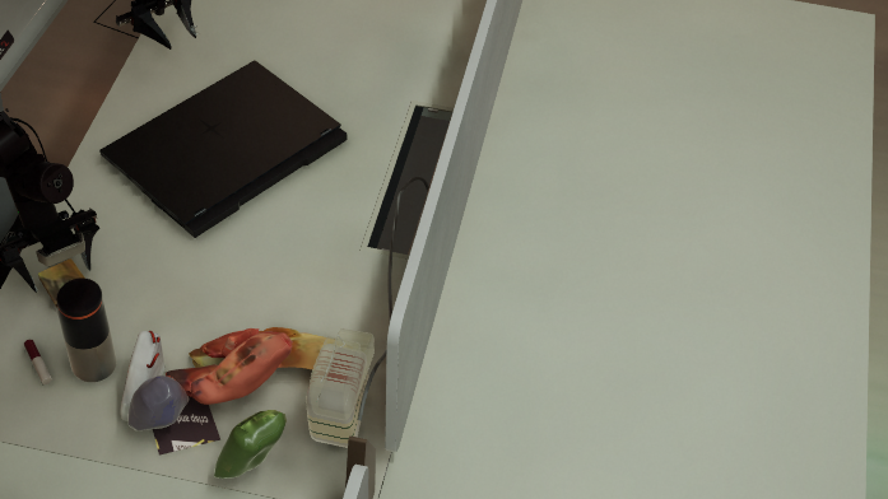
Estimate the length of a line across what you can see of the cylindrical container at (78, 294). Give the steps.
Actual span: about 6.8 cm
Opposite edges: (63, 335), (109, 325)
Span in pixels = sqrt((109 - 63)^2 + (335 - 325)^2) = 47 px
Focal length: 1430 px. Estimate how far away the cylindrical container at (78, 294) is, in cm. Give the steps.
Depth = focal length * actual span / span in pixels = 1430 * 6.8 / 47 = 206.9 cm
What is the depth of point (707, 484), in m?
2.182
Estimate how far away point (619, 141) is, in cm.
266.2
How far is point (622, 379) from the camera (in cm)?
230.1
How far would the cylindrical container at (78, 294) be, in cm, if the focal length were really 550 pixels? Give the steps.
Depth = focal length * actual span / span in pixels = 550 * 6.8 / 47 = 79.6 cm
